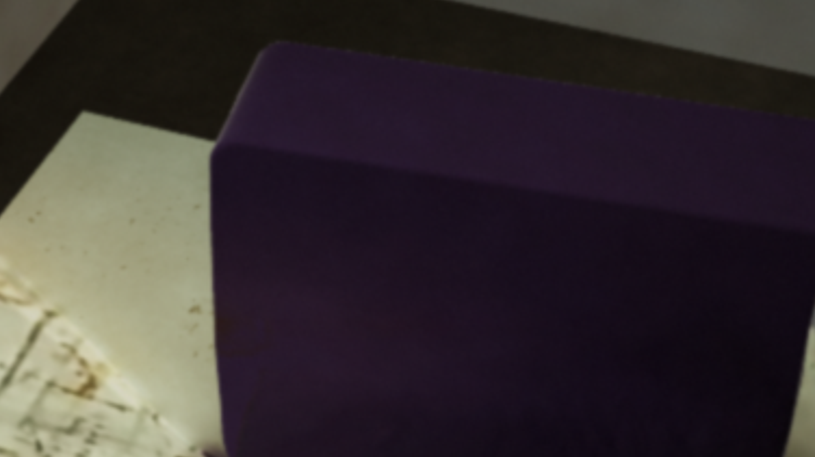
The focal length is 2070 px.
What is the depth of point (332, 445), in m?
3.068
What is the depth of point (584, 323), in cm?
276.5
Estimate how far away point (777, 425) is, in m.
2.794
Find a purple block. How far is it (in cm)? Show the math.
Location: (540, 336)
Edge pixels: (212, 266), (805, 353)
Size in pixels = √((805 - 212)² + (353 - 266)²) = 599 px
Real size ≈ 81.2 cm
Distance from the camera = focal length · real size / size in pixels = 2070 · 81.2 / 599 = 280.6 cm
